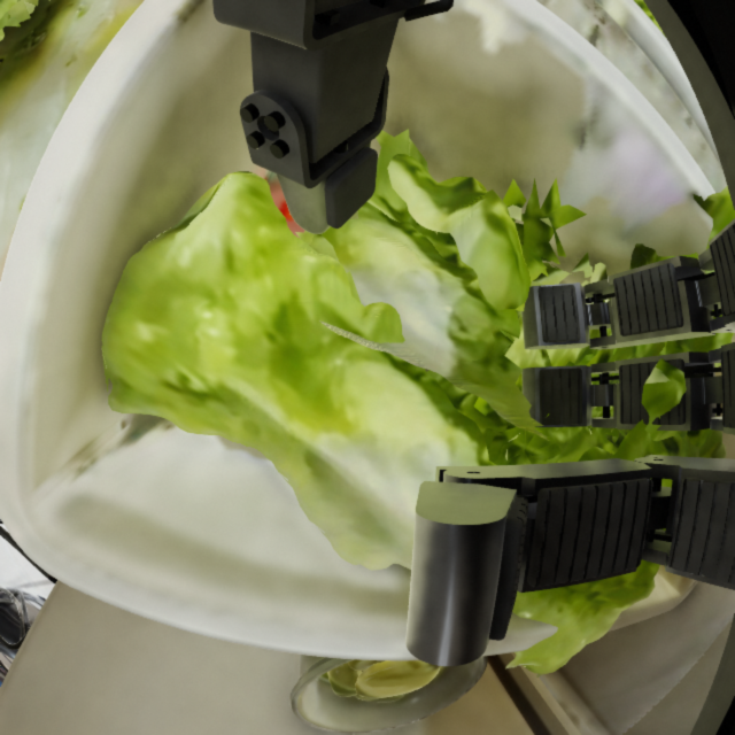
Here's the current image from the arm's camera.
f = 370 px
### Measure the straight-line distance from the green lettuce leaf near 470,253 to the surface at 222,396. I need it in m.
Roughly 0.085 m.

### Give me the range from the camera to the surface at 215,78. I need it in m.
Roughly 0.066 m.

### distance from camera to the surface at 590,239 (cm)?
Roughly 14.0 cm.

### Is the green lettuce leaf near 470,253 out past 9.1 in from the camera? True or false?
False.

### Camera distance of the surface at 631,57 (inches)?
Roughly 3.4 in.

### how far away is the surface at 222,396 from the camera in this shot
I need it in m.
Roughly 0.109 m.

